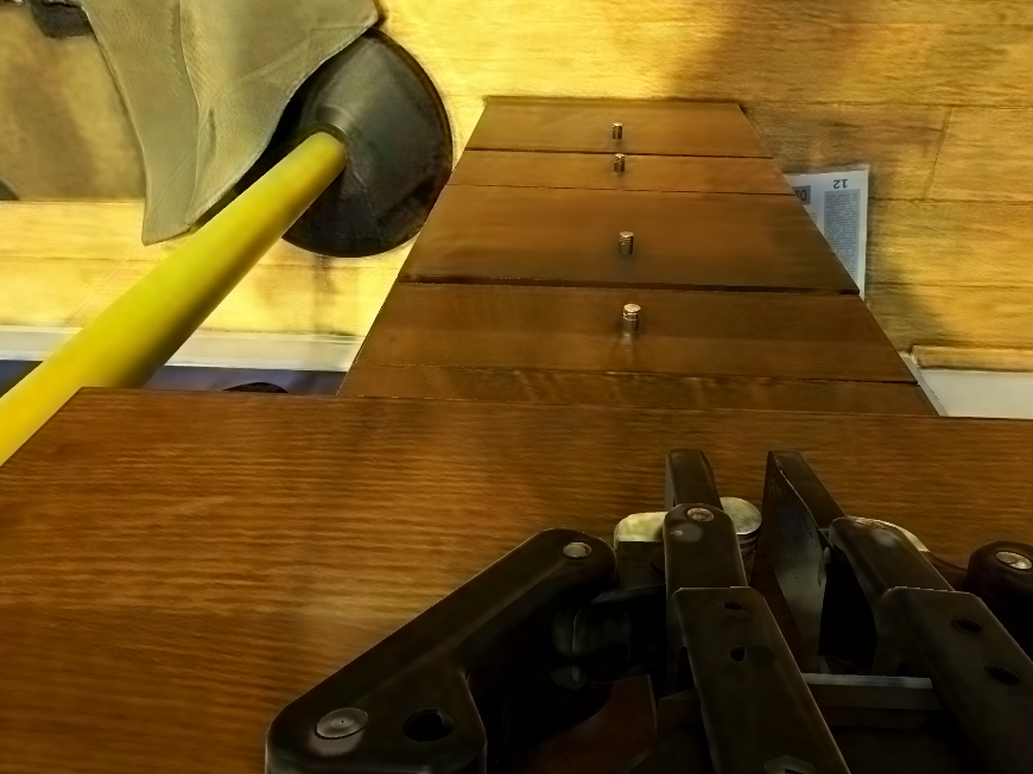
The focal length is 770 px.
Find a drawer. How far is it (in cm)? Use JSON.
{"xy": [601, 131], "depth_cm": 95.6}
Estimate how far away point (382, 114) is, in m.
1.092
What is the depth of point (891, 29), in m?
1.037
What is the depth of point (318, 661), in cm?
14.3
